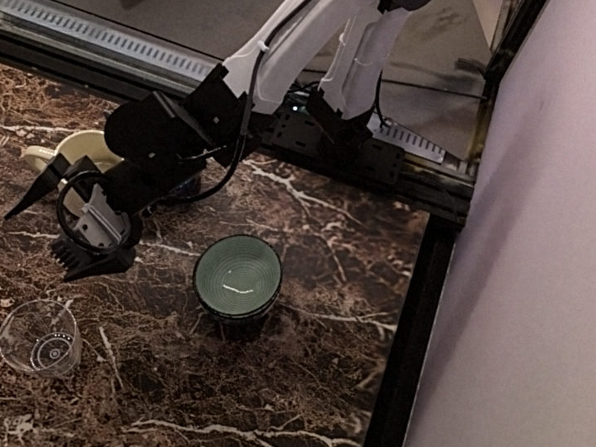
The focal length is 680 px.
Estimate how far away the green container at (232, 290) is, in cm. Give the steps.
Physical size ≈ 11.2 cm
Edge pixels: (207, 306), (269, 244)
Size in the image = √((269 - 207)² + (306 - 244)²) = 88 px
Depth = focal length · physical size / size in the image = 680 · 11.2 / 88 = 86.5 cm
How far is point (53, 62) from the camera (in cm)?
105.8
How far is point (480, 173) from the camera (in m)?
1.07
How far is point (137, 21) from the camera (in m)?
1.11
